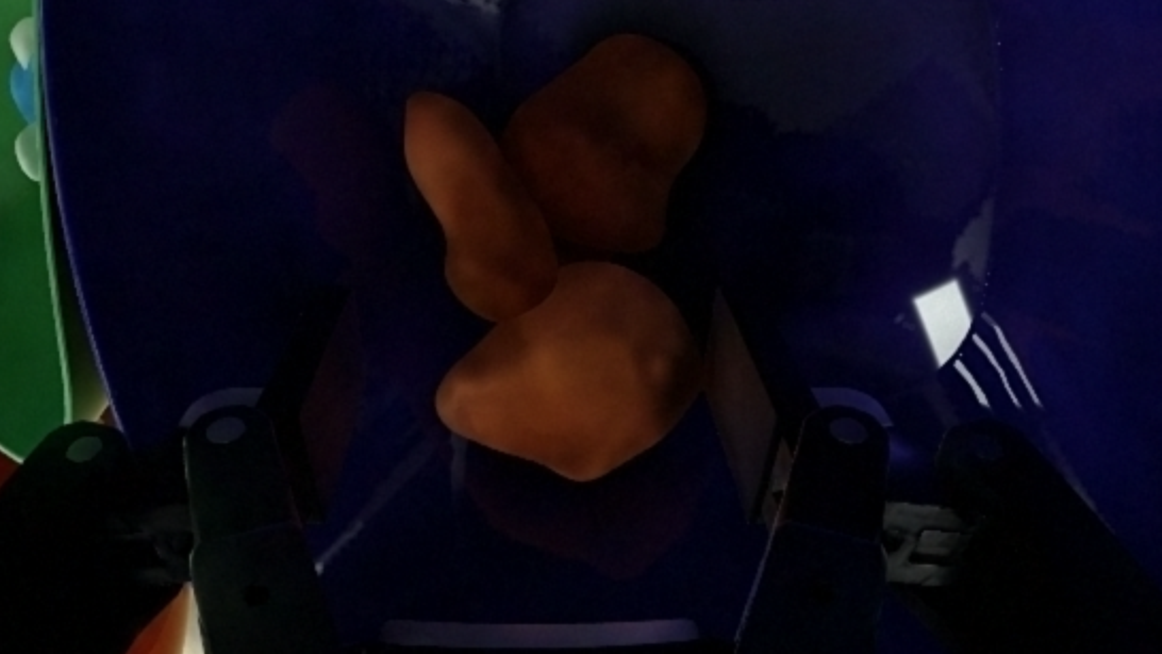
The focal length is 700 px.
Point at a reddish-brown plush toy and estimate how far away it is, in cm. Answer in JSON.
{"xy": [594, 339], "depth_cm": 11.4}
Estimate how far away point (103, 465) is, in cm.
7.1
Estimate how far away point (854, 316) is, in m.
0.134
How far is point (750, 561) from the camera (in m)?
0.128
